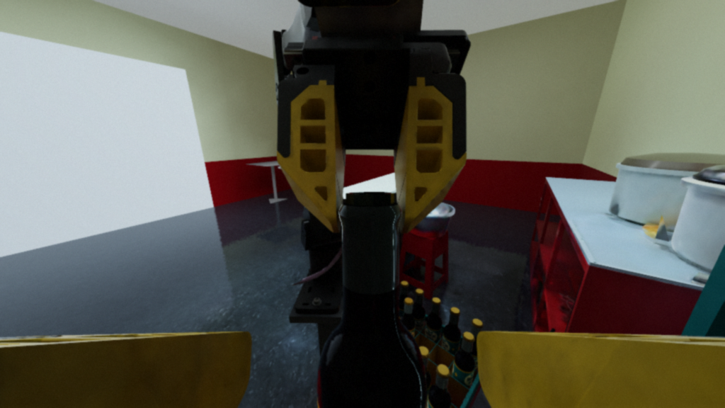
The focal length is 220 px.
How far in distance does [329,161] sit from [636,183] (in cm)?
152.7

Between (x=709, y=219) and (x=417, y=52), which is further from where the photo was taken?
(x=709, y=219)

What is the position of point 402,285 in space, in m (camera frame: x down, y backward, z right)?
(0.288, -0.789, 0.142)

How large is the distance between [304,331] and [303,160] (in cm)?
161.4

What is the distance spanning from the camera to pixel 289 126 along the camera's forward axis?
97 millimetres

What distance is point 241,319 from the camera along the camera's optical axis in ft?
5.023

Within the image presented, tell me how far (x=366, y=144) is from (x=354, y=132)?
0.013 meters

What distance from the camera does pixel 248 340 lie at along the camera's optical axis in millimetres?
61

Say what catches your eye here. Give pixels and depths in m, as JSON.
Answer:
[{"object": "red stool", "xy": [412, 245], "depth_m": 1.742}, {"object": "dark glass bottle", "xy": [440, 400], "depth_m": 0.502}]

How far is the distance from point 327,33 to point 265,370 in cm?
154.0

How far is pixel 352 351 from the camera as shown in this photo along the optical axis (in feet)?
0.302

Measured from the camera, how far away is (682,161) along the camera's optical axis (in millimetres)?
874

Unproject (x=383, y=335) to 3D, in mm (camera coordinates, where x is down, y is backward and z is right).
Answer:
(55, -93, 9)

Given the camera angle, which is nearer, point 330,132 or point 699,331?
point 330,132

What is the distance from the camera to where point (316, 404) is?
103.6 centimetres

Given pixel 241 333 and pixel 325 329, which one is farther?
pixel 325 329

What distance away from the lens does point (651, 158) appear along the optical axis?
963 mm

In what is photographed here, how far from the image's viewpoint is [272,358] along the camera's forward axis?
1.258 metres
